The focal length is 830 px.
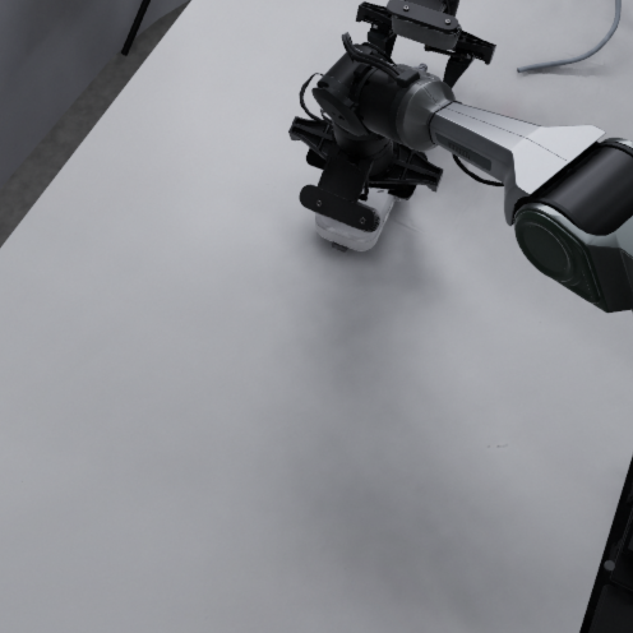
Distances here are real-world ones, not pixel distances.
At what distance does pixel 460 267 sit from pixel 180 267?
0.306 metres

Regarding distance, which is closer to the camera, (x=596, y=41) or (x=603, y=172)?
(x=603, y=172)

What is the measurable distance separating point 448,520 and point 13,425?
43.2 centimetres

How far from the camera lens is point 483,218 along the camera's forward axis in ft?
3.079

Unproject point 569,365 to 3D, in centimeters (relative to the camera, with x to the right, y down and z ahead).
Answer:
(26.7, 5.2, 86.7)

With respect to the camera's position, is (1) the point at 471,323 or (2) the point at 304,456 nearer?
(2) the point at 304,456

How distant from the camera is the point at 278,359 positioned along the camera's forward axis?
0.873 m

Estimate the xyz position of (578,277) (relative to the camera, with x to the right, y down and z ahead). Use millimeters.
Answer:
(172, -25, 533)

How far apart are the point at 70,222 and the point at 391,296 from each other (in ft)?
1.191

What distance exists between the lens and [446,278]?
90.8cm

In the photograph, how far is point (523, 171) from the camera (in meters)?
0.546

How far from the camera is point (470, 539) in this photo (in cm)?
79.9

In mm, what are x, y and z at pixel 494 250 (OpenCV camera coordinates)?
(200, -74, 922)

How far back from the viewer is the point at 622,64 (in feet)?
3.376

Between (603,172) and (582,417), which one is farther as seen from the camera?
(582,417)

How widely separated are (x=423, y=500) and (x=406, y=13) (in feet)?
1.621

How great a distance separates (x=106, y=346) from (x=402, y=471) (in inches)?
12.91

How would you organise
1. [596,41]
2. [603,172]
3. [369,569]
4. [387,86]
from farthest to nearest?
1. [596,41]
2. [369,569]
3. [387,86]
4. [603,172]

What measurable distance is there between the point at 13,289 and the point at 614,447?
64.4 centimetres

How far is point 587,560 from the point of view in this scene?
2.589 ft

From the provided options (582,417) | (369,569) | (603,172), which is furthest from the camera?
(582,417)

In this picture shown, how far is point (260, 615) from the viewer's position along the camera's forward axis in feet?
2.547

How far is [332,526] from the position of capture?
806mm
